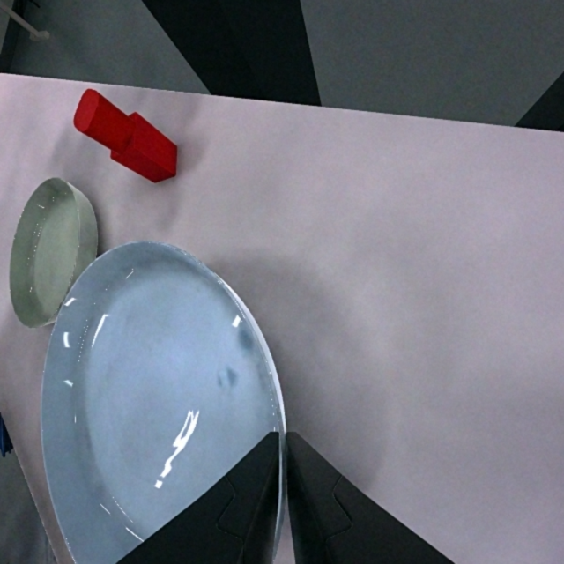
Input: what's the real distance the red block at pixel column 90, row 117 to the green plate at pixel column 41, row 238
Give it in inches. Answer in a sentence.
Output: The 3D distance between the red block at pixel column 90, row 117 and the green plate at pixel column 41, row 238 comes to 10.5 in.
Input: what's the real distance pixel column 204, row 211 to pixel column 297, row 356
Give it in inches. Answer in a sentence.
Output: The 3D distance between pixel column 204, row 211 and pixel column 297, row 356 comes to 5.5 in.
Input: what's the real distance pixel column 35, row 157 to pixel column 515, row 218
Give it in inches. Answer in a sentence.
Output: The 3D distance between pixel column 35, row 157 and pixel column 515, row 218 comes to 23.4 in.
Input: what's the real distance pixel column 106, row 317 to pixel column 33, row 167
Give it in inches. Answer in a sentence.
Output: The 3D distance between pixel column 106, row 317 and pixel column 33, row 167 comes to 15.6 in.
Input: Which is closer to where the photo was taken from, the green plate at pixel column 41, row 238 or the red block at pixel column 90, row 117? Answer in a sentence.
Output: Between the green plate at pixel column 41, row 238 and the red block at pixel column 90, row 117, the one more in the foreground is the red block.
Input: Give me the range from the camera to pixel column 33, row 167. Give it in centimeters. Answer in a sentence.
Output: The range from the camera to pixel column 33, row 167 is 31.5 cm.
